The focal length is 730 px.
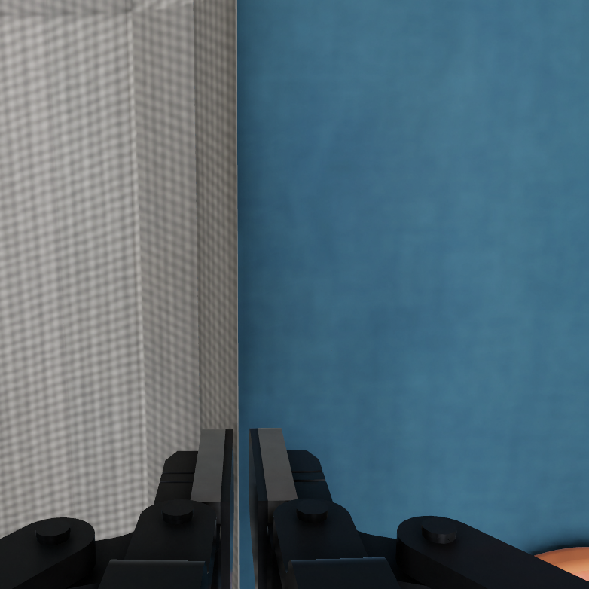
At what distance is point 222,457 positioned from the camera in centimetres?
13.8

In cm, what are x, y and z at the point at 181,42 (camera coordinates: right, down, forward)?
(-2.6, -5.7, 16.5)

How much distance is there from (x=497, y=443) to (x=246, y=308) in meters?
0.080

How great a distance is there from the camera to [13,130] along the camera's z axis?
17.6 centimetres

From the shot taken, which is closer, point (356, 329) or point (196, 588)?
point (196, 588)

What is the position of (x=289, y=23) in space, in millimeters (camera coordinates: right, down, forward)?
(-1, -66, 181)

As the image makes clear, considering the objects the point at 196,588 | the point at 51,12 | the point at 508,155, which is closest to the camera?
the point at 196,588

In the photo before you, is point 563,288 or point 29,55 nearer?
point 29,55

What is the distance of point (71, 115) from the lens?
0.176m

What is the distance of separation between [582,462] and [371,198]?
9.6cm

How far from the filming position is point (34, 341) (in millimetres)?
187

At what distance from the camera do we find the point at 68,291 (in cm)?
18.5

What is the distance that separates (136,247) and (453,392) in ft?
0.308

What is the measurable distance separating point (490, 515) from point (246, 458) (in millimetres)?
72

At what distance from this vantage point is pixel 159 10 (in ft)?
0.545

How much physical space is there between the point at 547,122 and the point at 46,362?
0.143m

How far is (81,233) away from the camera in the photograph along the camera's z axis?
182 mm

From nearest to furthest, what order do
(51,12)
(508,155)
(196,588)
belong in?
1. (196,588)
2. (51,12)
3. (508,155)

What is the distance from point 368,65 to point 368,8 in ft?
0.044

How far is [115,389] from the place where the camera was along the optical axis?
0.189 metres

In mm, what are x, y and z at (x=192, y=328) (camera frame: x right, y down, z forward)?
(-25, 8, 176)

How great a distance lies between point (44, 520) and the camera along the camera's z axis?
11.0 cm

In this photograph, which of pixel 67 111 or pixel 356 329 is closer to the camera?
pixel 67 111
